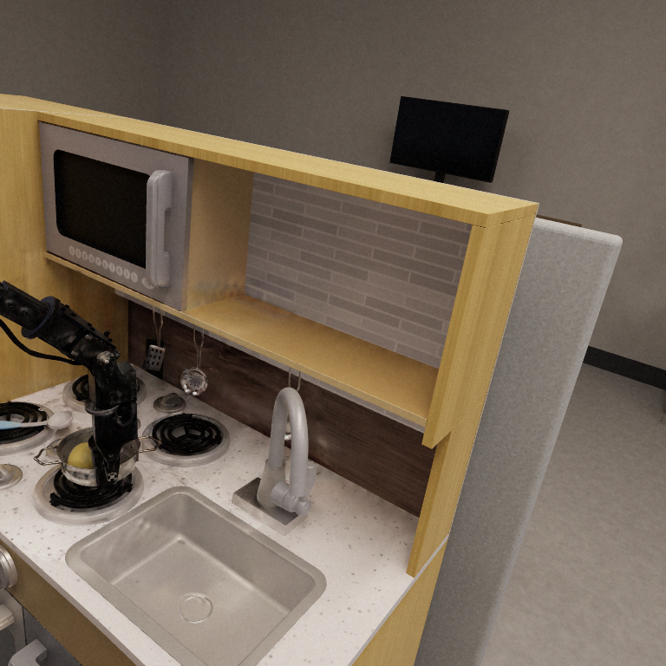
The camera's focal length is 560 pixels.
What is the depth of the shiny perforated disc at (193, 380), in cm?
90.8
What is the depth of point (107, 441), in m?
0.645
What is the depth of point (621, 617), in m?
1.460
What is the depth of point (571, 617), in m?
1.437
